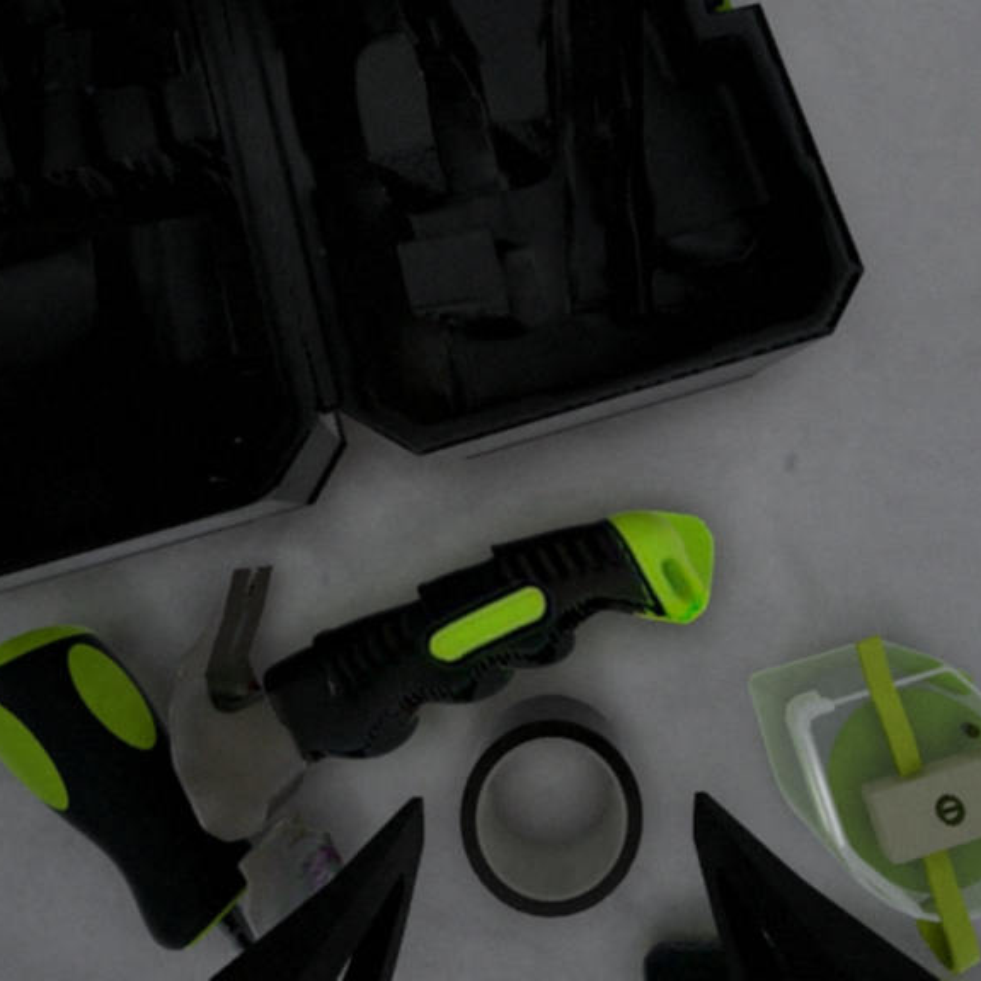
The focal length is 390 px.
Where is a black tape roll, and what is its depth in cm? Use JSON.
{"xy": [493, 843], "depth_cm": 11.1}
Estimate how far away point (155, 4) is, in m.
0.150
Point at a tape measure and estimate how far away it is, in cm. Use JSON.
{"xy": [826, 721], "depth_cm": 10.3}
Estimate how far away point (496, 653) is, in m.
0.111
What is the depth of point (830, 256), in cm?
10.8
